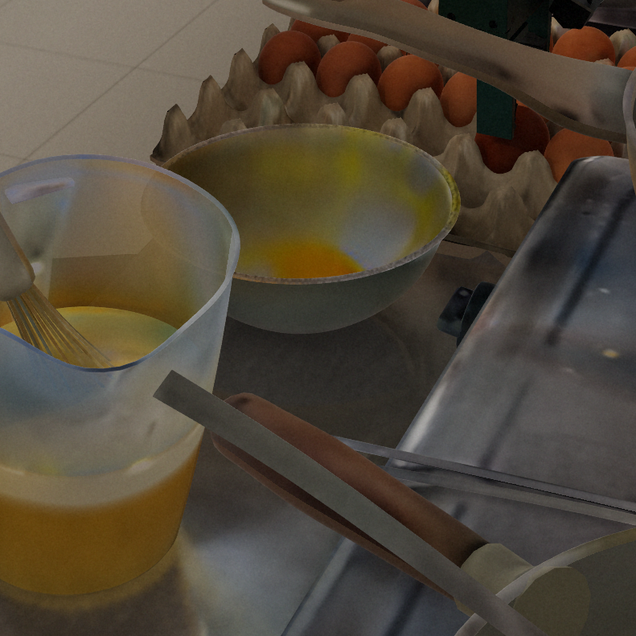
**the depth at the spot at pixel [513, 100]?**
Maybe 1.080 meters.

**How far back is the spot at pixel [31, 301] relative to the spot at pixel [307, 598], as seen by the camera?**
It's 0.150 meters deeper.

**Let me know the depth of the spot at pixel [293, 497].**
0.581 meters.

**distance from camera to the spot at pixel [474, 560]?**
The depth is 0.517 meters.

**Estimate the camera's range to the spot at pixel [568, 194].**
It's 0.948 meters away.

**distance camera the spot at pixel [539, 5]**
It's roughly 1.049 meters from the lens.

